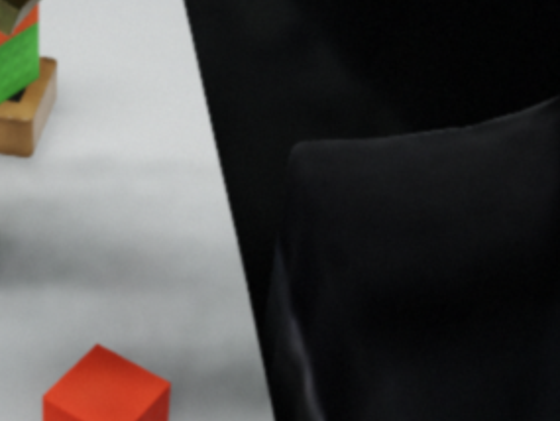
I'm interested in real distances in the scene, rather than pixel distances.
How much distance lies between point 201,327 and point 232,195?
2.806 ft

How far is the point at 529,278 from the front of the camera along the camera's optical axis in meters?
0.834

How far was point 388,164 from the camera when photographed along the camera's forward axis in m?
0.955

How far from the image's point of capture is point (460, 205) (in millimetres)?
898

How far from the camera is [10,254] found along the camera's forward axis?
3.052ft

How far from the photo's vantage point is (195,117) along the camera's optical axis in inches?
42.47

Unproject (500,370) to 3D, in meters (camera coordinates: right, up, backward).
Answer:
(0.127, -0.093, -0.795)

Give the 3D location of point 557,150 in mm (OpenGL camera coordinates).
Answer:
(178, 39, -881)

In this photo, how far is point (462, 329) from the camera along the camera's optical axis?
32.53 inches

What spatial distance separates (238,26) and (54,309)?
0.755m

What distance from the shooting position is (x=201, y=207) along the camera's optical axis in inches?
39.05

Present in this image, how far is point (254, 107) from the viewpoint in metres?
1.655

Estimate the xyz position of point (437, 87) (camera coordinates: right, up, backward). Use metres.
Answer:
(0.197, 0.155, -1.698)

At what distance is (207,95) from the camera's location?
1665 mm

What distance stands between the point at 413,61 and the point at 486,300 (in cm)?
87.8
